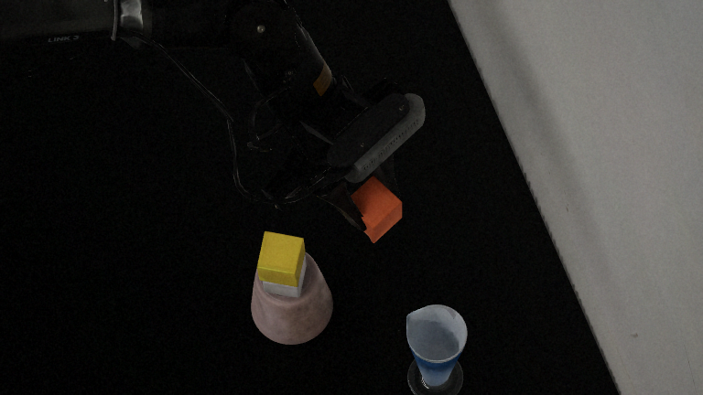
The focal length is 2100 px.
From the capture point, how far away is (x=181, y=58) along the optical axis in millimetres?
2053

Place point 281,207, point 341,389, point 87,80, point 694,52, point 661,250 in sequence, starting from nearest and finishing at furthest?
point 694,52
point 661,250
point 281,207
point 341,389
point 87,80

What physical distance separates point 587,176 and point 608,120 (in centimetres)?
14.3

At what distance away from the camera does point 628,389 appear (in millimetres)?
1876

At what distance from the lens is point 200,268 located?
196.8 cm

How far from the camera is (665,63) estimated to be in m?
1.405

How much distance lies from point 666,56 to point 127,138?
0.758 metres

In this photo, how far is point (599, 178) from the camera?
170.7cm

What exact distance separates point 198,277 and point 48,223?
0.154 meters

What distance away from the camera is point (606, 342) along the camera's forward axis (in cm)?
189.9

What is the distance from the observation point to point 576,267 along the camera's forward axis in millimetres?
1916

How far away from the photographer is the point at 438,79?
2037 mm

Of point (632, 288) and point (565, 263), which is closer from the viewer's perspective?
point (632, 288)

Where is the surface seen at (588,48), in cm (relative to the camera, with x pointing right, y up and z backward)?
(17.9, 11.3, -159.5)

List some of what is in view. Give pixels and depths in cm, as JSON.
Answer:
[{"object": "white block", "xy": [269, 286], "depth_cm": 184.9}, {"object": "blue cup", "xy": [426, 340], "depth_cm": 186.9}, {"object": "yellow block", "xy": [281, 261], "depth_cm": 181.4}, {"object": "orange block", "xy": [374, 201], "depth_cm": 177.4}, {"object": "pink cup", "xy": [303, 322], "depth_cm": 190.1}]

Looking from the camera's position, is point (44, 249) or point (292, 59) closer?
point (292, 59)

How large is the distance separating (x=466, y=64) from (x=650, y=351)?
0.419 metres

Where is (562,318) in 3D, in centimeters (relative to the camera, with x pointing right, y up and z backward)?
(19.4, -11.2, -193.8)
